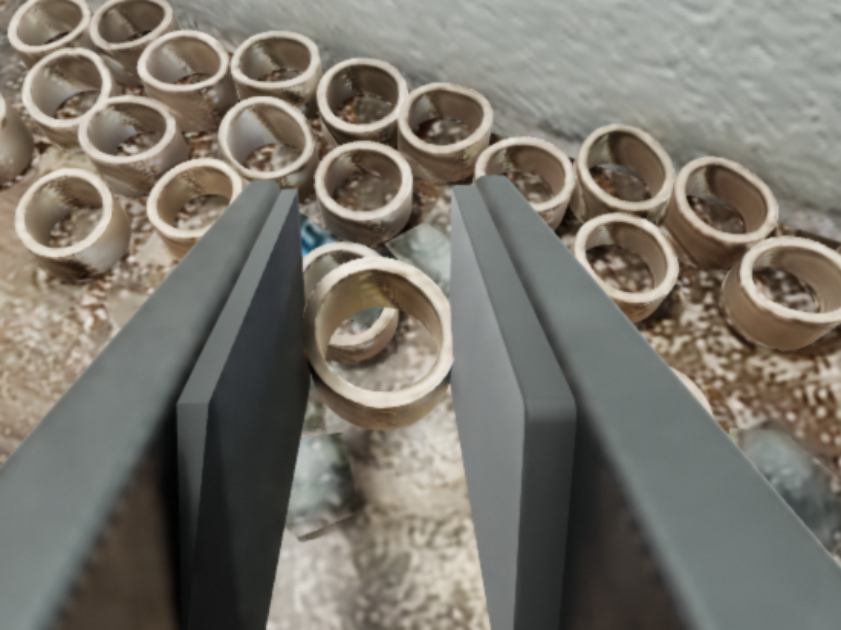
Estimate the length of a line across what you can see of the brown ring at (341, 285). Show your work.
True size ≈ 2.3 cm
Edges: (377, 256), (377, 429)
Size in pixels = 429 - 256 = 173 px
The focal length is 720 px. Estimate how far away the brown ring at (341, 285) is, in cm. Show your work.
Depth = focal length × true size / size in pixels = 720 × 2.3 / 173 = 9.6 cm
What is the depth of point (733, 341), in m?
0.14
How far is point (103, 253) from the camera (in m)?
0.15
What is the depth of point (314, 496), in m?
0.13
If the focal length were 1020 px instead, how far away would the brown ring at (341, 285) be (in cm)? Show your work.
Depth = focal length × true size / size in pixels = 1020 × 2.3 / 173 = 13.6 cm
